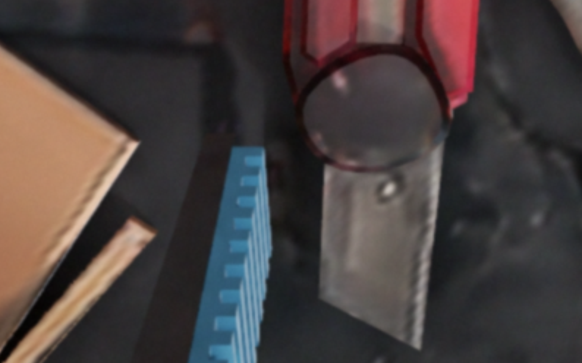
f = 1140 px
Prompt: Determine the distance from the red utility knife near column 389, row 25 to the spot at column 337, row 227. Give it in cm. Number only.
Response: 4.1

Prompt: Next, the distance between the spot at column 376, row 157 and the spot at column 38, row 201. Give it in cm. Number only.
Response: 6.9

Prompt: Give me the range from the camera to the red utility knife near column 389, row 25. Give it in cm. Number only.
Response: 20.3

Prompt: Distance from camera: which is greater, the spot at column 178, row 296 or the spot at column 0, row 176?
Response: spot at column 0, row 176

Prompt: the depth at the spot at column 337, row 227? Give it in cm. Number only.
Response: 21.8

